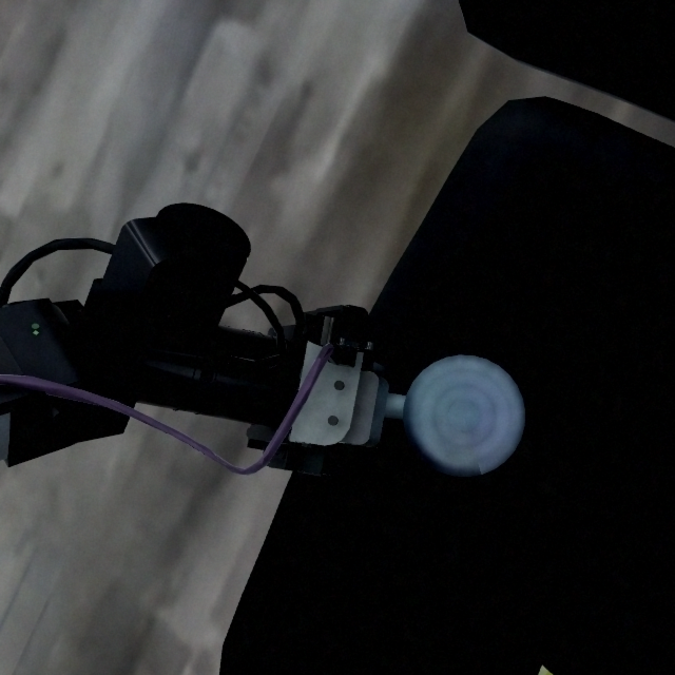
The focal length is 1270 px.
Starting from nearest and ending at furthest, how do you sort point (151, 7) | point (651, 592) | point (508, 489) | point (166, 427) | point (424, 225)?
1. point (166, 427)
2. point (651, 592)
3. point (508, 489)
4. point (424, 225)
5. point (151, 7)

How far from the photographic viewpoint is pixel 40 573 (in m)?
1.671

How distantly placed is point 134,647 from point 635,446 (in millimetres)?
950

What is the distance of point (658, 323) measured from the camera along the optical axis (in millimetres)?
776

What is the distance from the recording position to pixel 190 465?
1555mm

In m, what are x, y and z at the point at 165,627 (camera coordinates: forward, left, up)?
(1.539, 0.209, -0.351)

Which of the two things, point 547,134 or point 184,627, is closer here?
point 547,134

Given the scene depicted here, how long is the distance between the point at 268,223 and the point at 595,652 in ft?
2.863

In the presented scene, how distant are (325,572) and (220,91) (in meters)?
0.889

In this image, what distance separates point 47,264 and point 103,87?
25.6 centimetres

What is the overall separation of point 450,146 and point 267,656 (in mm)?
698

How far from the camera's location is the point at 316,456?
2.526 feet

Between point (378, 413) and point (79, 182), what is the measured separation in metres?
1.122

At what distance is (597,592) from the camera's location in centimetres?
77.6

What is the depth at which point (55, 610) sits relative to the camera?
1.646 m

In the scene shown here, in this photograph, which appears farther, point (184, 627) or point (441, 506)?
point (184, 627)

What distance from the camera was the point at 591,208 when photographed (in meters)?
0.807

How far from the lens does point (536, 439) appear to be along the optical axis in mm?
806

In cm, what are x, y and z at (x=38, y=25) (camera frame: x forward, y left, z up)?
(183.5, 43.3, 45.1)

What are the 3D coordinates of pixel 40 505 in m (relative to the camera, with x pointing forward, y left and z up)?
(1.690, 0.396, -0.224)

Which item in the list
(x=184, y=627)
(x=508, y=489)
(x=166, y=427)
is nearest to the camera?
(x=166, y=427)

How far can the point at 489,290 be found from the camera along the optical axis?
0.841 meters
